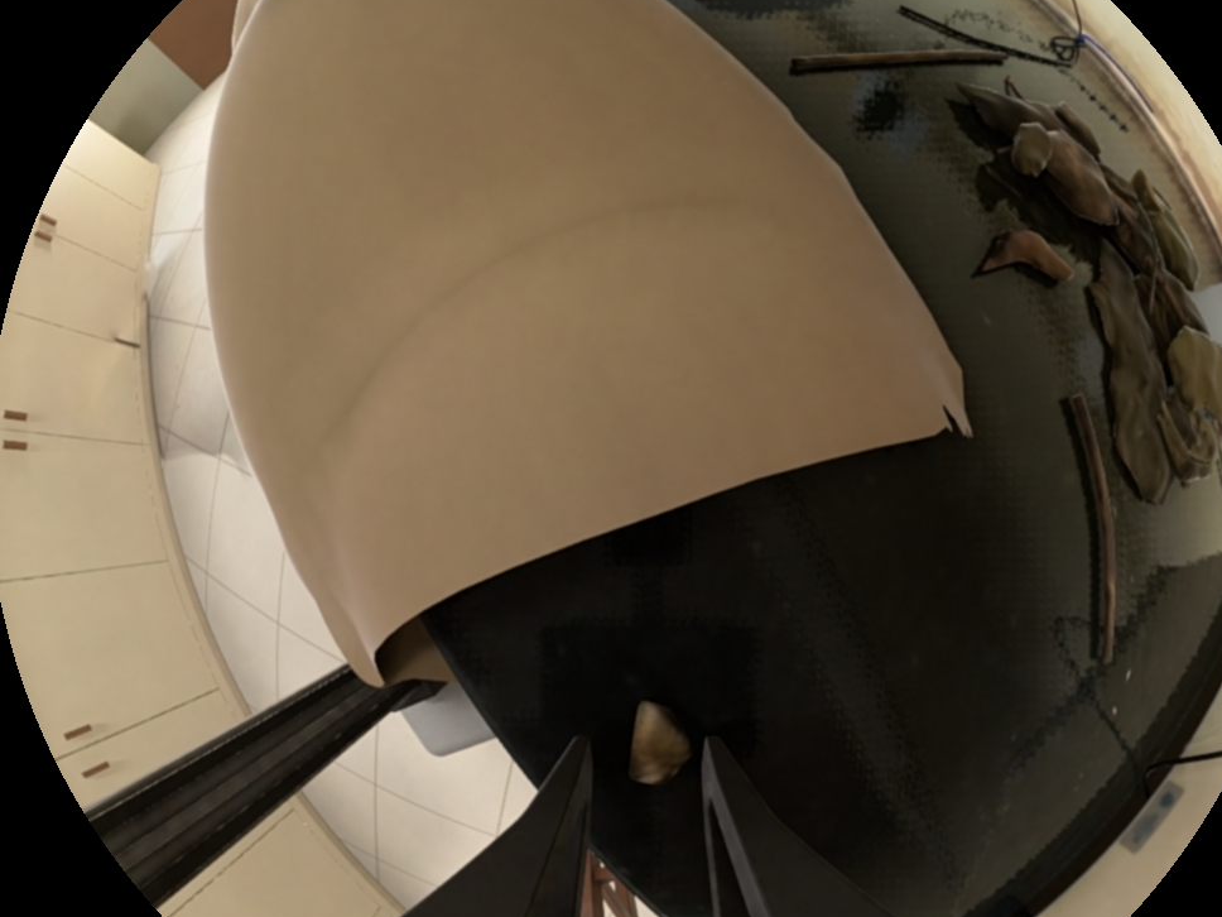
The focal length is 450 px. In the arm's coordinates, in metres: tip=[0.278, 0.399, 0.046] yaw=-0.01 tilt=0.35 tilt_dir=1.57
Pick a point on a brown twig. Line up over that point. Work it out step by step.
Brown twig: at (806, 63)
Spot straight below the gripper: (647, 744)
Gap right in the picture ≈ 0.055 m
Gap up in the picture ≈ 0.214 m
Picture right, in the arm's axes = (cos(yaw), sin(yaw)) = (cos(-0.01), sin(-0.01)) = (1.000, -0.010)
Picture up, in the arm's axes = (-sin(yaw), cos(yaw)) = (0.010, 1.000)
Move = gap right · picture right + gap up · picture up = 0.055 · (1.000, -0.010) + 0.214 · (0.010, 1.000) = (0.057, 0.213) m
Target = tip + move = (0.278, 0.399) + (0.057, 0.213) = (0.335, 0.612) m
Distance to move = √(0.057² + 0.213²) = 0.220 m
Lined up already (within 0.02 m)? 0.220 ≥ 0.02, so no
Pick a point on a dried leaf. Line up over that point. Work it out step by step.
Dried leaf: at (1139, 449)
Spot straight below the gripper: (647, 744)
Gap right in the picture ≈ 0.189 m
Gap up in the picture ≈ 0.078 m
Picture right, in the arm's axes = (cos(yaw), sin(yaw)) = (cos(-0.01), sin(-0.01)) = (1.000, -0.010)
Picture up, in the arm's axes = (-sin(yaw), cos(yaw)) = (0.010, 1.000)
Move = gap right · picture right + gap up · picture up = 0.189 · (1.000, -0.010) + 0.078 · (0.010, 1.000) = (0.190, 0.076) m
Target = tip + move = (0.278, 0.399) + (0.190, 0.076) = (0.468, 0.475) m
Distance to move = √(0.190² + 0.076²) = 0.205 m
Lined up already (within 0.02 m)? 0.205 ≥ 0.02, so no
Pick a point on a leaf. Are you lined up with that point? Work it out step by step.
Leaf: at (1066, 171)
Spot straight below the gripper: (647, 744)
Gap right in the picture ≈ 0.157 m
Gap up in the picture ≈ 0.183 m
Picture right, in the arm's axes = (cos(yaw), sin(yaw)) = (cos(-0.01), sin(-0.01)) = (1.000, -0.010)
Picture up, in the arm's axes = (-sin(yaw), cos(yaw)) = (0.010, 1.000)
Move = gap right · picture right + gap up · picture up = 0.157 · (1.000, -0.010) + 0.183 · (0.010, 1.000) = (0.159, 0.181) m
Target = tip + move = (0.278, 0.399) + (0.159, 0.181) = (0.437, 0.580) m
Distance to move = √(0.159² + 0.181²) = 0.241 m
Lined up (within 0.02 m)? 0.241 ≥ 0.02, so no
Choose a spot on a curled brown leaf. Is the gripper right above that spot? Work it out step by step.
Curled brown leaf: at (1050, 263)
Spot straight below the gripper: (647, 744)
Gap right in the picture ≈ 0.141 m
Gap up in the picture ≈ 0.142 m
Picture right, in the arm's axes = (cos(yaw), sin(yaw)) = (cos(-0.01), sin(-0.01)) = (1.000, -0.010)
Picture up, in the arm's axes = (-sin(yaw), cos(yaw)) = (0.010, 1.000)
Move = gap right · picture right + gap up · picture up = 0.141 · (1.000, -0.010) + 0.142 · (0.010, 1.000) = (0.142, 0.141) m
Target = tip + move = (0.278, 0.399) + (0.142, 0.141) = (0.420, 0.540) m
Distance to move = √(0.142² + 0.141²) = 0.200 m
Lined up (within 0.02 m)? 0.200 ≥ 0.02, so no
